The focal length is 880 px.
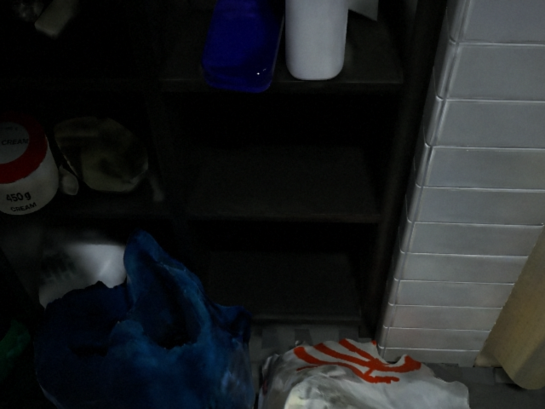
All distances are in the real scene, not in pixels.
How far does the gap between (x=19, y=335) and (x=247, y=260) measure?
362mm

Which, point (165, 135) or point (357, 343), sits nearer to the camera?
point (165, 135)

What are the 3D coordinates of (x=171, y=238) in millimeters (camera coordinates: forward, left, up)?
(1396, 160, -53)

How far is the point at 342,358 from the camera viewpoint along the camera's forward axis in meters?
1.18

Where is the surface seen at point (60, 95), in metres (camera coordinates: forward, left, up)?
(1.156, 0.279, 0.143)

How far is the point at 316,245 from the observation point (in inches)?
54.52

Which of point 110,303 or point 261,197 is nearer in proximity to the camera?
point 261,197

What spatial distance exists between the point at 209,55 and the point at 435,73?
0.686 ft

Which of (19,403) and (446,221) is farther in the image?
(19,403)

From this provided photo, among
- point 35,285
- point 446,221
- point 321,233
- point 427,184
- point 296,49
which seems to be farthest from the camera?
point 321,233

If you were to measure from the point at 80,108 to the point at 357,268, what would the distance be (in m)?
0.49

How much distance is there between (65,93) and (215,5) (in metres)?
0.37

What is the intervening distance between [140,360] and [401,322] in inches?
14.80

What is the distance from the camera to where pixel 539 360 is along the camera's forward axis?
3.882ft

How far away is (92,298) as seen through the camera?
1227mm

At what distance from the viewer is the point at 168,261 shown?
111.6 cm

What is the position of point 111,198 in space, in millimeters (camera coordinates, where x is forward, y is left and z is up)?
(1072, 196, 8)

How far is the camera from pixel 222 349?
110.8 centimetres

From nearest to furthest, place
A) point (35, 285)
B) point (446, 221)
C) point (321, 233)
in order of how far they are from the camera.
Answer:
point (446, 221), point (35, 285), point (321, 233)

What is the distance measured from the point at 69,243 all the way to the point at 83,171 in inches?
11.93

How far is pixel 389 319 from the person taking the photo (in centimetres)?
122.1

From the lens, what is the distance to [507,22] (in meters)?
0.71

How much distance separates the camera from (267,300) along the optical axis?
52.65 inches
